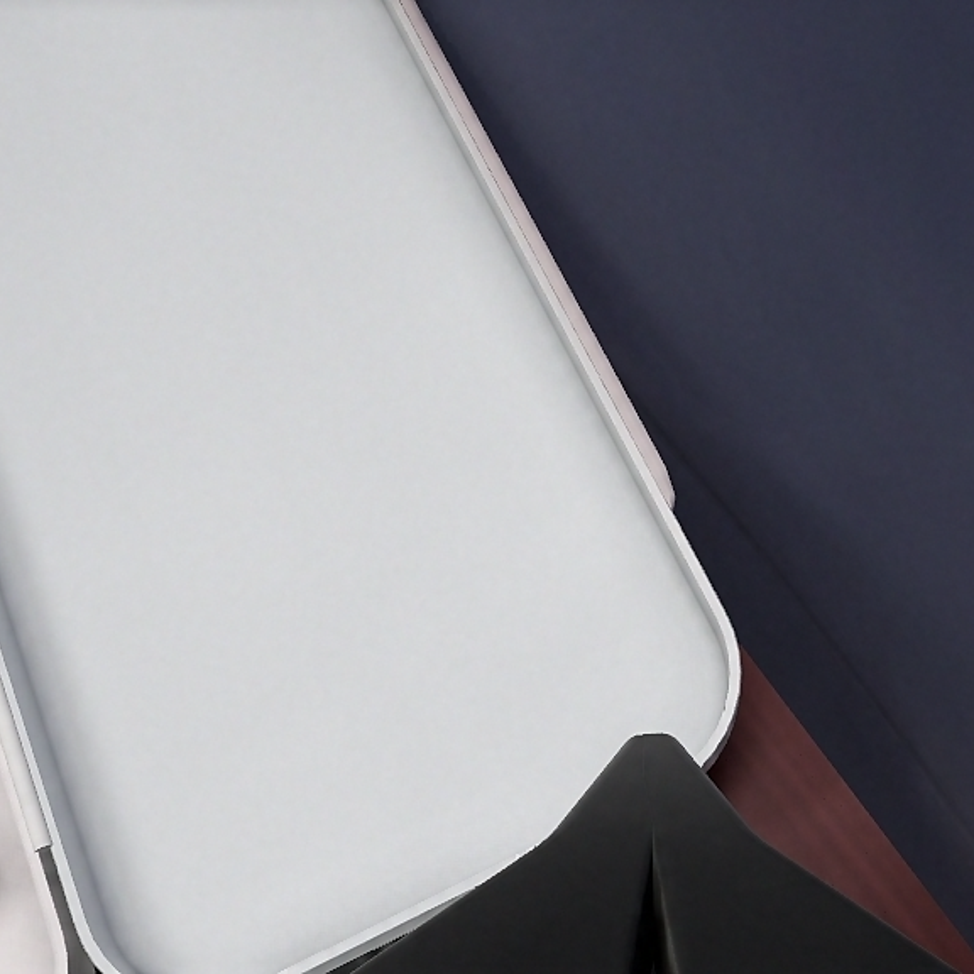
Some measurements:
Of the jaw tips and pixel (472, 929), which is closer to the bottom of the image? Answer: Pixel (472, 929).
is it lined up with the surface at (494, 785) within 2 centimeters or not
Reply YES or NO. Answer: NO.
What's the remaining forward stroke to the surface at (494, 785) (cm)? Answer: 4.3 centimeters.
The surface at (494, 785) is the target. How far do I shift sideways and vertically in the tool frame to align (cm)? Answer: 2.1 centimeters to the left and 3.0 centimeters down.
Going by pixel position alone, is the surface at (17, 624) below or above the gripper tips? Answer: Above.
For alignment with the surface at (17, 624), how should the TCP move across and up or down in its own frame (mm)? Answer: 88 millimeters to the left and 15 millimeters down.
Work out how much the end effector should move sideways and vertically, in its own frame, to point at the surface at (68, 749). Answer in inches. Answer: 3.1 inches to the left and 1.1 inches down.
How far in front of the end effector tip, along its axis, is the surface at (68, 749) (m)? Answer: 0.048 meters.
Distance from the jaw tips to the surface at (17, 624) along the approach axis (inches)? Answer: 2.3 inches.
